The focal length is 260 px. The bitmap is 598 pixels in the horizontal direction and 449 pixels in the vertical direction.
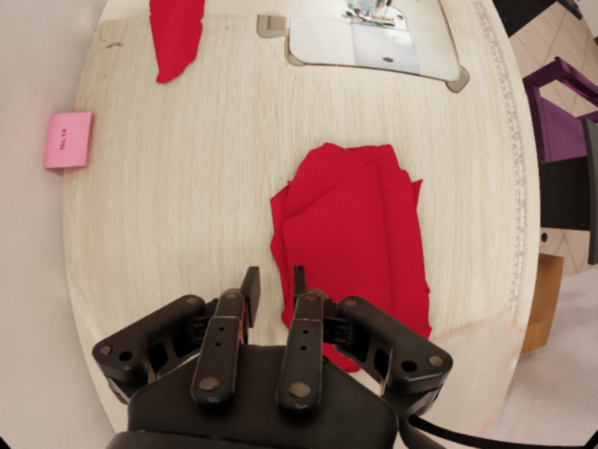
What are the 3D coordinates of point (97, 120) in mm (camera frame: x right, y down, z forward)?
(-209, -108, 198)

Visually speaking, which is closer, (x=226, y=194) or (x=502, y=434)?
(x=226, y=194)

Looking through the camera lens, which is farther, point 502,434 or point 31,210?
point 502,434

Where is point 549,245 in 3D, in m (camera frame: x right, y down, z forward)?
(1.469, 0.121, 1.015)

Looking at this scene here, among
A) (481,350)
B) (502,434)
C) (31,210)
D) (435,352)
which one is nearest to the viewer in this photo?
(435,352)

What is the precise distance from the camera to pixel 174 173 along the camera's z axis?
0.202 meters

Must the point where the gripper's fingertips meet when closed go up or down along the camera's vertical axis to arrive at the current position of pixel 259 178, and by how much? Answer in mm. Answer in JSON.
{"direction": "up", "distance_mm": 73}

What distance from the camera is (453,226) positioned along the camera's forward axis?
8.22 inches

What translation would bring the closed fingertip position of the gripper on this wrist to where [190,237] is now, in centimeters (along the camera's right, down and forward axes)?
(-7.7, -2.5, 4.1)

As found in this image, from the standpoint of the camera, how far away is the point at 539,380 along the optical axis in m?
0.352

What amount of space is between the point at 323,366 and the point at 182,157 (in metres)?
0.195

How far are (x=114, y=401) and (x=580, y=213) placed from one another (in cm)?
77.4

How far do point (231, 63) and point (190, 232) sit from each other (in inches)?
6.13

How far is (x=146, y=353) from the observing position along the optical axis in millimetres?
79

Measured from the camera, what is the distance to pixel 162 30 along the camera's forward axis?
0.632ft

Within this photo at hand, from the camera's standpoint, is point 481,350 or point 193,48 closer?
point 193,48

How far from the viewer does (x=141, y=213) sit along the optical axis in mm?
203

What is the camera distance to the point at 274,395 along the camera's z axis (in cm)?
6.6

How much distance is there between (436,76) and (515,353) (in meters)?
0.339

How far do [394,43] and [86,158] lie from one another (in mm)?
330

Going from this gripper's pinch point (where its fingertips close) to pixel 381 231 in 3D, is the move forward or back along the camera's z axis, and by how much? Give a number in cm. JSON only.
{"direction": "forward", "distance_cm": 3.3}

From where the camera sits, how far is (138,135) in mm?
200

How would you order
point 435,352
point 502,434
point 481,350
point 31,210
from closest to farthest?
point 435,352 < point 31,210 < point 481,350 < point 502,434

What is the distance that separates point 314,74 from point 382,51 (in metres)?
0.074

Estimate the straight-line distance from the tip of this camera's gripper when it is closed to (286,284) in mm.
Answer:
43

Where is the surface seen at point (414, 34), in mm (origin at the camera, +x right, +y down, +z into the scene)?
(120, -197, 200)

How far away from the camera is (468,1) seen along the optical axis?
199 millimetres
